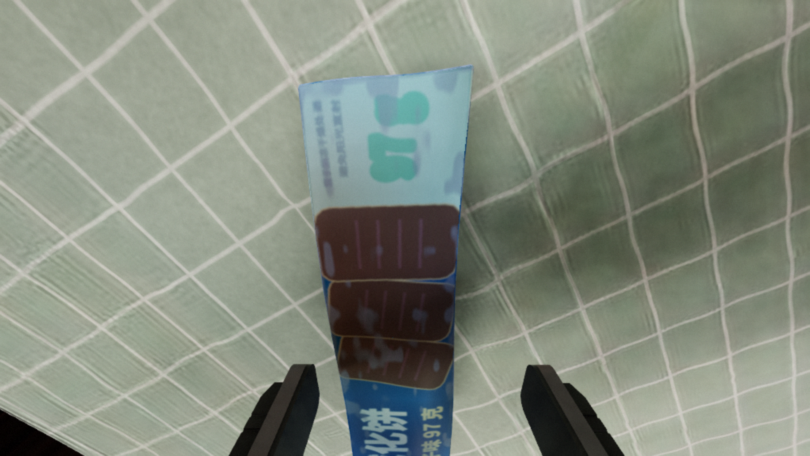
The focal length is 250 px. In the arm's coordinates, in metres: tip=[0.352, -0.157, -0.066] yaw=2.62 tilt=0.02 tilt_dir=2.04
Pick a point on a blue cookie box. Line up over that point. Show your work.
Blue cookie box: pixel (353, 142)
Spot straight below the gripper: (418, 356)
Offset right in the picture ≈ -0.020 m
Offset up in the picture ≈ 0.084 m
Picture right, in the arm's axes = (cos(yaw), sin(yaw)) = (cos(2.62), sin(2.62)) = (-0.867, 0.498)
Picture up, in the arm's axes = (-sin(yaw), cos(yaw)) = (-0.498, -0.867)
Move = offset right × picture right + offset up × picture up = -0.020 × (-0.867, 0.498) + 0.084 × (-0.498, -0.867) = (-0.024, -0.083) m
New position = tip + move = (0.352, -0.157) + (-0.024, -0.083) = (0.328, -0.240) m
Distance to move = √((-0.024)² + (-0.083)²) = 0.086 m
Already lined up (within 0.02 m)? 0.086 ≥ 0.02, so no
